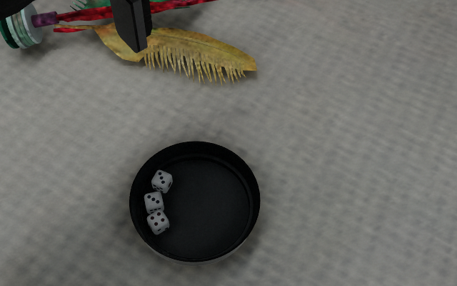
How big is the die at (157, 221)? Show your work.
True size ≈ 1.3 cm
Edges: (152, 213), (163, 230)
Size in the image = √((163 − 152)² + (230 − 213)²) = 20 px
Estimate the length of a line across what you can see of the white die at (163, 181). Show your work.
True size ≈ 1.3 cm
Edges: (153, 177), (170, 185)
Size in the image = √((170 − 153)² + (185 − 177)²) = 19 px
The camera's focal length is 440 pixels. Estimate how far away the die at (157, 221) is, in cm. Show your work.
Depth = focal length × true size / size in the image = 440 × 1.3 / 20 = 28.6 cm
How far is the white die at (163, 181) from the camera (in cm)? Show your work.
Depth = focal length × true size / size in the image = 440 × 1.3 / 19 = 30.1 cm
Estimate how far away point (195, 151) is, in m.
0.307
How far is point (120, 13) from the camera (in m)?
0.236
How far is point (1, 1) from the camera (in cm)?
17.2
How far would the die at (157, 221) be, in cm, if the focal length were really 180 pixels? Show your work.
Depth = focal length × true size / size in the image = 180 × 1.3 / 20 = 11.7 cm
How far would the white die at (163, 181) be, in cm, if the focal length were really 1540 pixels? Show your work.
Depth = focal length × true size / size in the image = 1540 × 1.3 / 19 = 105.4 cm
